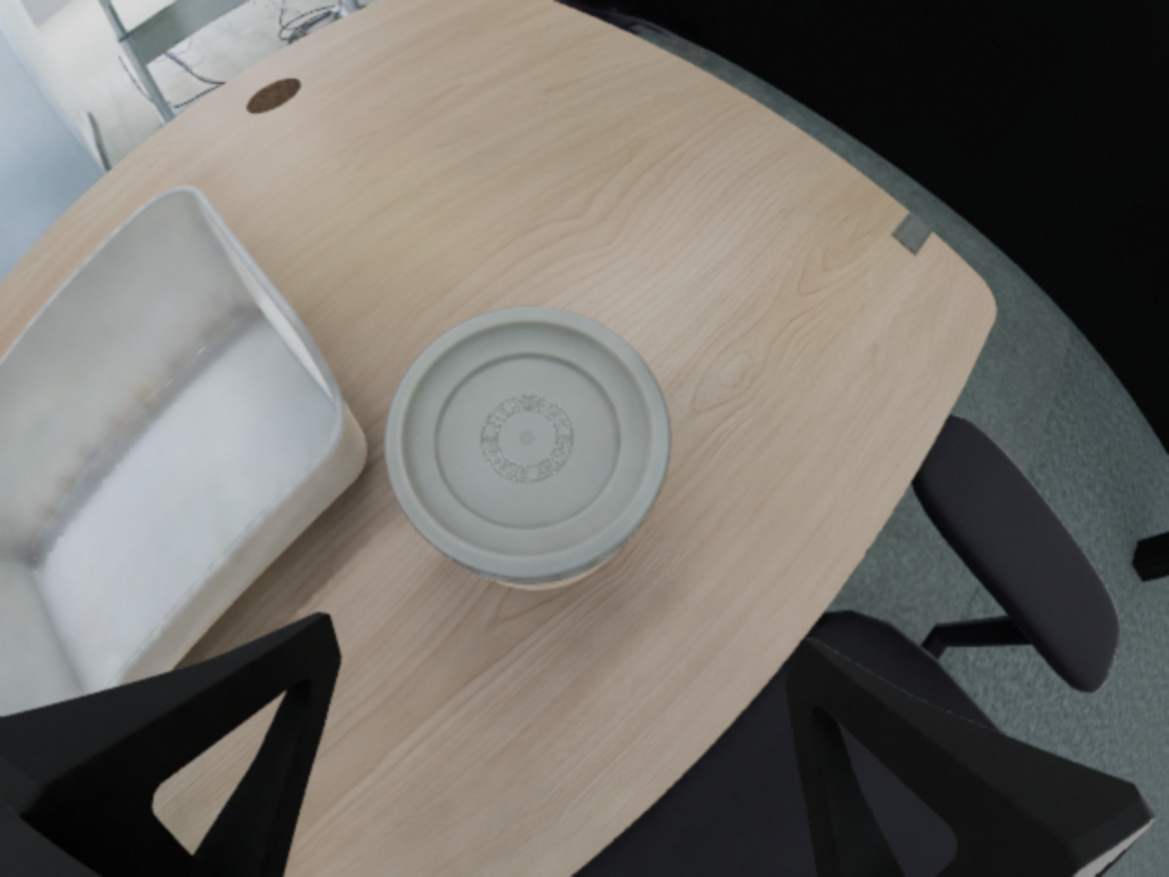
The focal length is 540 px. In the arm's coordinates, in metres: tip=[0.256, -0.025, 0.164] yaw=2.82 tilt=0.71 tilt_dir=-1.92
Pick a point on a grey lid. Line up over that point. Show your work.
Grey lid: pixel (556, 468)
Where the gripper would land: (560, 642)
Offset right in the image ≈ -0.005 m
Offset up in the image ≈ 0.049 m
Image right, in the arm's axes = (cos(yaw), sin(yaw)) = (cos(2.82), sin(2.82)) = (-0.949, 0.316)
Image up, in the arm's axes = (-sin(yaw), cos(yaw)) = (-0.316, -0.949)
Move = offset right × image right + offset up × image up = -0.005 × (-0.949, 0.316) + 0.049 × (-0.316, -0.949) = (-0.011, -0.048) m
Target = tip + move = (0.256, -0.025) + (-0.011, -0.048) = (0.245, -0.073) m
Distance to move = √((-0.011)² + (-0.048)²) = 0.049 m
Lined up to begin with (within 0.02 m)? 0.049 ≥ 0.02, so no
